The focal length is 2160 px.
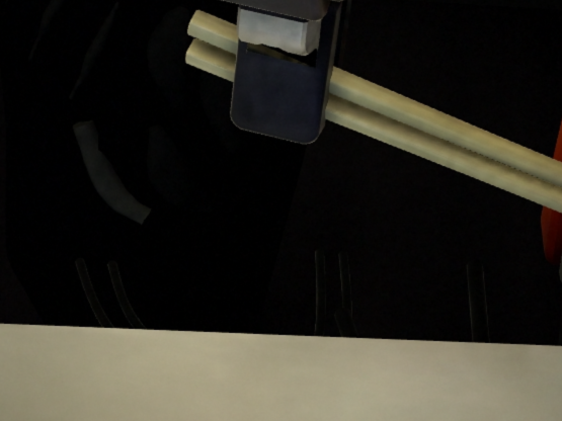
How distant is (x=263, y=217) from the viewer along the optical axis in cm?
202.7

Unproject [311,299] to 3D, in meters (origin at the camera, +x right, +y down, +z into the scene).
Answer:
(0.032, 0.092, 2.237)

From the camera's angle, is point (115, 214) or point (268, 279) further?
point (268, 279)

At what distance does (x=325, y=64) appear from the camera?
495mm

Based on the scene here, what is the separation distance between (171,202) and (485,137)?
4.783 ft

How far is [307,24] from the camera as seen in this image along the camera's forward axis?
0.478 m

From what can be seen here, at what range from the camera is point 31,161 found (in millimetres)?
1959

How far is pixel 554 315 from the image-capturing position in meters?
2.224

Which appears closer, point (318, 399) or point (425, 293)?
point (318, 399)

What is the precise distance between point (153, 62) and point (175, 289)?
0.808ft

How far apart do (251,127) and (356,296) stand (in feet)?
5.717

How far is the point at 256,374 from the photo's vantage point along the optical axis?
30.37 inches

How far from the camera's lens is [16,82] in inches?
76.04

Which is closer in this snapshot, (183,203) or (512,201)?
(183,203)

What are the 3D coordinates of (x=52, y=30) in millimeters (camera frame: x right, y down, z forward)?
(-199, -156, 1875)

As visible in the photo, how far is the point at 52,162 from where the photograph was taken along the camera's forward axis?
76.66 inches

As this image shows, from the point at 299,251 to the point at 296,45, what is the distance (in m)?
1.842

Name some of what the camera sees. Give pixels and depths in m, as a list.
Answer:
- chopstick [384, 130]: 0.504 m
